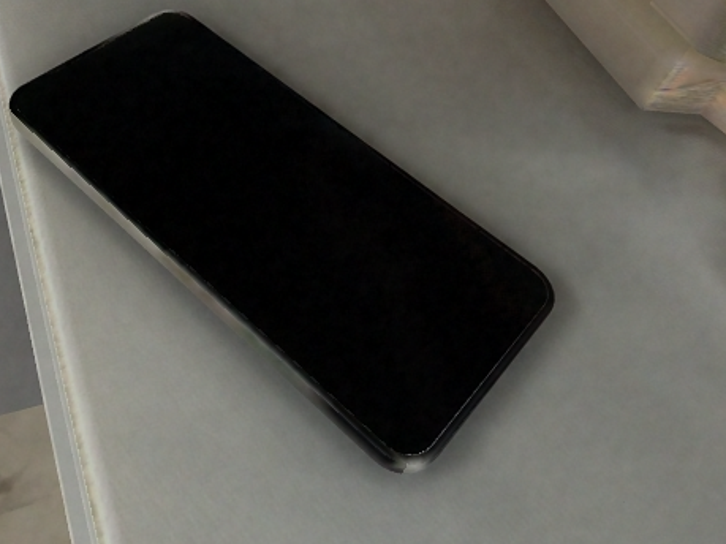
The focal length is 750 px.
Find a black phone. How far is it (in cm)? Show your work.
Position in the image: (318, 256)
Endpoints: (69, 60), (490, 390)
Apparent span = sqrt((490 - 69)**2 + (390 - 60)**2) = 535 px
Real span ~ 16.9 cm
Distance from the camera = focal length * real span / apparent span = 750 * 16.9 / 535 = 23.7 cm
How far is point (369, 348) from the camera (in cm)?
20.1
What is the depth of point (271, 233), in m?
0.221
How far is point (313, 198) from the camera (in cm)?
23.1
